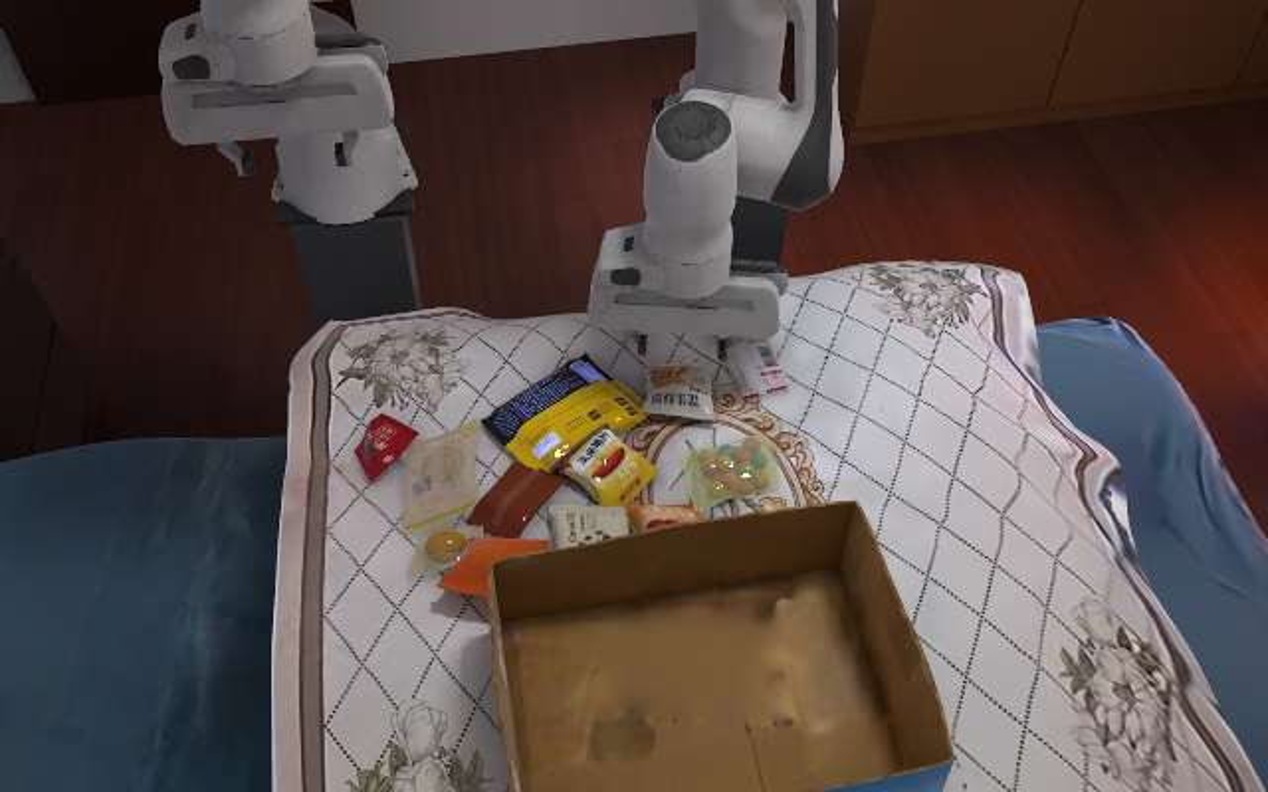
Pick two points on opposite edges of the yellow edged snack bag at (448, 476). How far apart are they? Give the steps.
True size ≈ 7.1 cm
Endpoints: (406, 476), (475, 476)
Size in pixels = 475 - 406 = 69 px
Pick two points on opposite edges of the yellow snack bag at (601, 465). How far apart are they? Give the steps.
True size ≈ 8.3 cm
Endpoints: (576, 443), (635, 495)
Size in pixels = √((635 - 576)² + (495 - 443)²) = 79 px
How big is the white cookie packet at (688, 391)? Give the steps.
True size ≈ 6.9 cm
Endpoints: (648, 391), (711, 391)
Size in pixels = 711 - 648 = 63 px
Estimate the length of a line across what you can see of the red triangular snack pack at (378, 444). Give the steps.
True size ≈ 6.2 cm
Endpoints: (360, 463), (402, 421)
Size in pixels = √((402 - 360)² + (463 - 421)²) = 59 px
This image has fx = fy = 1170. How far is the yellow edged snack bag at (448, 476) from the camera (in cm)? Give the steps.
Depth = focal length · true size / size in pixels = 1170 · 7.1 / 69 = 120.4 cm
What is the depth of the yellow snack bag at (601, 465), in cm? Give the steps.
Depth = focal length · true size / size in pixels = 1170 · 8.3 / 79 = 122.9 cm
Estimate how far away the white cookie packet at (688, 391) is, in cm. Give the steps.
Depth = focal length · true size / size in pixels = 1170 · 6.9 / 63 = 128.1 cm
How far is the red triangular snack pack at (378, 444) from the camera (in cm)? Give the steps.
Depth = focal length · true size / size in pixels = 1170 · 6.2 / 59 = 122.9 cm
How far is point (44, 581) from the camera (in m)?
1.496
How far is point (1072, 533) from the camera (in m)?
1.187
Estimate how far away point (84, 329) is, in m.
2.557
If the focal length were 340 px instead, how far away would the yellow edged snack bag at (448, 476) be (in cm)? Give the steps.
Depth = focal length · true size / size in pixels = 340 · 7.1 / 69 = 35.0 cm
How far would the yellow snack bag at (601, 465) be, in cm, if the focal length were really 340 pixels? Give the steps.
Depth = focal length · true size / size in pixels = 340 · 8.3 / 79 = 35.7 cm
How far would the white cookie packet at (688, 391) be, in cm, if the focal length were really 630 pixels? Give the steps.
Depth = focal length · true size / size in pixels = 630 · 6.9 / 63 = 69.0 cm
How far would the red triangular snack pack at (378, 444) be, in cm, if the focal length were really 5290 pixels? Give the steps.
Depth = focal length · true size / size in pixels = 5290 · 6.2 / 59 = 555.9 cm
